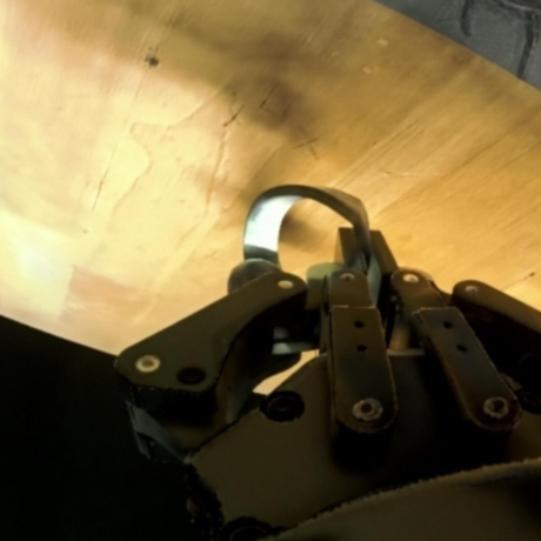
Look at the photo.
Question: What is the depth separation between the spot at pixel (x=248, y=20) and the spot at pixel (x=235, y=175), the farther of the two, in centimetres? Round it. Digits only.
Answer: 8

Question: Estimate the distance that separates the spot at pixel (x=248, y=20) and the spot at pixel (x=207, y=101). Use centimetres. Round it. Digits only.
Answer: 5

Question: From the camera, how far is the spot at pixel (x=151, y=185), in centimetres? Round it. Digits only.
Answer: 24

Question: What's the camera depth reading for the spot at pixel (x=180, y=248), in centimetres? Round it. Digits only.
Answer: 30

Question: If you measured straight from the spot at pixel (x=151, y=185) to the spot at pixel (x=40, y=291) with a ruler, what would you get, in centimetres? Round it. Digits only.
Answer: 24

